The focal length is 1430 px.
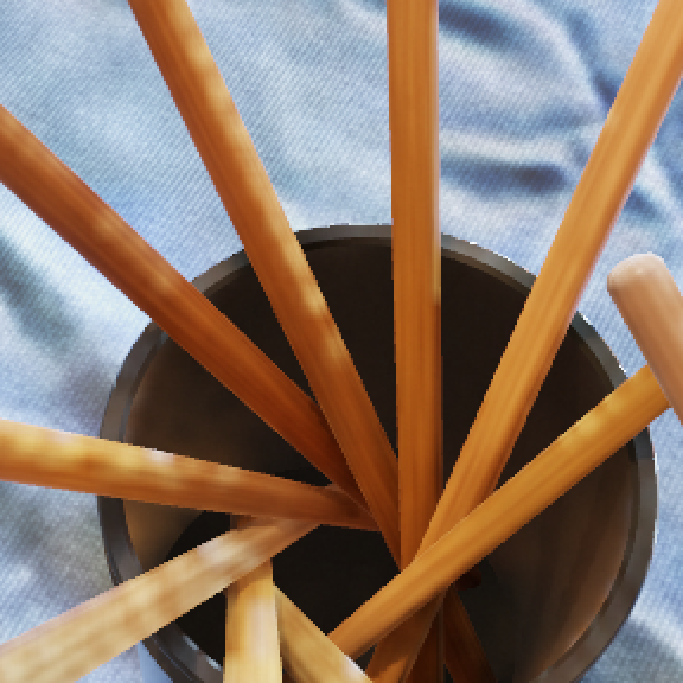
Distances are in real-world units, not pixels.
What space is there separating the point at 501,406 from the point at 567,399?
0.01 metres

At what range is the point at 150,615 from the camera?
0.572 feet

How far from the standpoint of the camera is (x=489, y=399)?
222 mm

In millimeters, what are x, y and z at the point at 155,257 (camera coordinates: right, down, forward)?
(-26, -12, 198)

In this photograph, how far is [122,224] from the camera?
19.1 centimetres

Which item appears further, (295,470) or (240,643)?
(295,470)

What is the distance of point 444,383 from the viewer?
0.26 m

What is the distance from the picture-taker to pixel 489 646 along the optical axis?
29.4 centimetres

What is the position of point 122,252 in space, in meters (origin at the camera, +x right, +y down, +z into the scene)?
(-0.029, -0.012, 0.190)

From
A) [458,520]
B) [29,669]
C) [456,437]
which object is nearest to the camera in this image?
[29,669]

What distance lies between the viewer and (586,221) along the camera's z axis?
0.20 m

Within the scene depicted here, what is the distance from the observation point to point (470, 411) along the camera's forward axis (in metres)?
0.26

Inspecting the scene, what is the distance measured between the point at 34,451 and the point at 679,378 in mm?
77

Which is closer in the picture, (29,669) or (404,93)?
(29,669)

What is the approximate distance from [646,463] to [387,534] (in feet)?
0.19

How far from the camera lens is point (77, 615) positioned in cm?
15.8

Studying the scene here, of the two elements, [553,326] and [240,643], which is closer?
[240,643]

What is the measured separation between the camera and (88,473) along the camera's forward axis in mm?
184

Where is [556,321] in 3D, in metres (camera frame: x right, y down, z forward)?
(0.031, -0.003, 0.212)

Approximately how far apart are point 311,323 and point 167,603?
0.06 meters

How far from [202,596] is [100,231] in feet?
0.17

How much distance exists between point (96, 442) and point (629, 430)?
0.244 ft

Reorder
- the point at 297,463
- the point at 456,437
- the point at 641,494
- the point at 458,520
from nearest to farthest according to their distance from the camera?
the point at 641,494 < the point at 458,520 < the point at 456,437 < the point at 297,463
